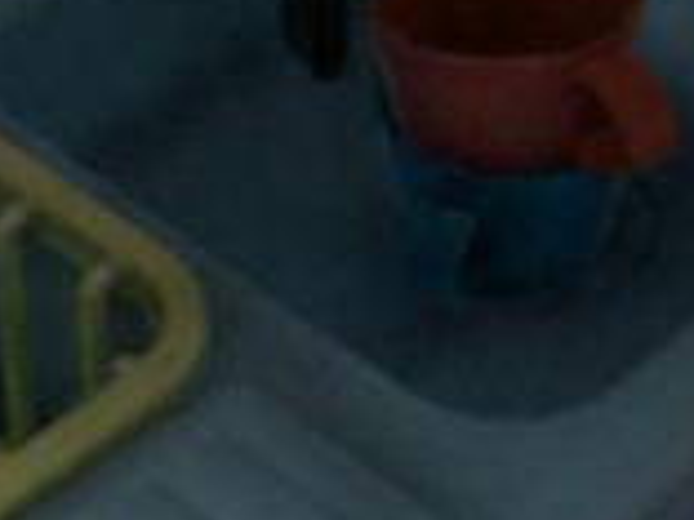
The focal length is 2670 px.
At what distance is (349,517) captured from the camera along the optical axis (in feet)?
1.502

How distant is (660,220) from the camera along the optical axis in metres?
0.602

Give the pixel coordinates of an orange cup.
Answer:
[460, 68]

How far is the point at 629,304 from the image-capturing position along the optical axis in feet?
1.911

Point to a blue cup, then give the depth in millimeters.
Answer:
(531, 237), 565 millimeters

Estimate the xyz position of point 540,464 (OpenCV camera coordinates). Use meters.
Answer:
(0.034, 0.036, 0.468)

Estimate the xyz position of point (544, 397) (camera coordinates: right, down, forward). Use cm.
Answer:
(4.2, 2.9, 56.3)

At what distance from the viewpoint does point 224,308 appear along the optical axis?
1.636 feet

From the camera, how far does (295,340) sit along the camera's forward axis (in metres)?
0.492

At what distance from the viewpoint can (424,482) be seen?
466 mm

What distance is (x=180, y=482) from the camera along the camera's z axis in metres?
0.465

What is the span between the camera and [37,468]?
460 millimetres
